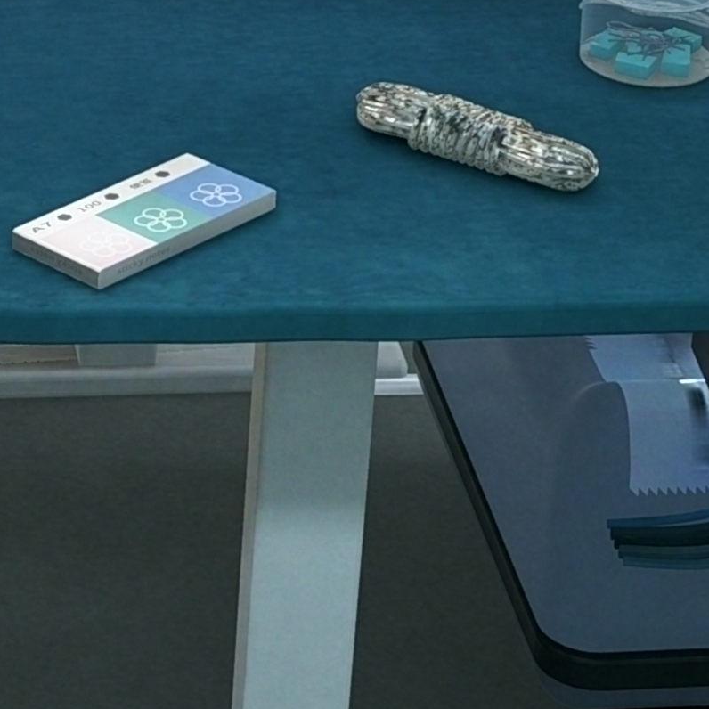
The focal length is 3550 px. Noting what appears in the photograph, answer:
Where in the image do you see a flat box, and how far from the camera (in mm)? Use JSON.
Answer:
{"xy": [93, 256], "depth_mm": 2249}

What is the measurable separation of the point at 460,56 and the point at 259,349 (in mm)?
282

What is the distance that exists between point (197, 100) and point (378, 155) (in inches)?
5.79

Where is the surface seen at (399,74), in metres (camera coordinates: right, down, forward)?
(0.033, -0.203, 2.565)

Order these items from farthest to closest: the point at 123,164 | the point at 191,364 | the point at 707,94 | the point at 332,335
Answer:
1. the point at 191,364
2. the point at 707,94
3. the point at 123,164
4. the point at 332,335

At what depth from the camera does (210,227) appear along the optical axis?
7.571 ft

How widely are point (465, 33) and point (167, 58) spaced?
0.23m

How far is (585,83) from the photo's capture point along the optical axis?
2574 mm

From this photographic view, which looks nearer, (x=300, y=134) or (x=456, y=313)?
(x=456, y=313)

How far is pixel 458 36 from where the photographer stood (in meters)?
2.63

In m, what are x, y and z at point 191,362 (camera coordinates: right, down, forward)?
(-0.167, 0.009, 3.617)

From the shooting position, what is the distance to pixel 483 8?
2.68 m

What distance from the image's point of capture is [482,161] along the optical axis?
2.42m

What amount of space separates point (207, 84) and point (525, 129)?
0.805 ft

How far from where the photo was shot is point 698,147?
249.0cm

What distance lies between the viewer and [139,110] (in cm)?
248.1

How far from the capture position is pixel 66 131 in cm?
244.2

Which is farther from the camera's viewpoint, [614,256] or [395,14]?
[395,14]
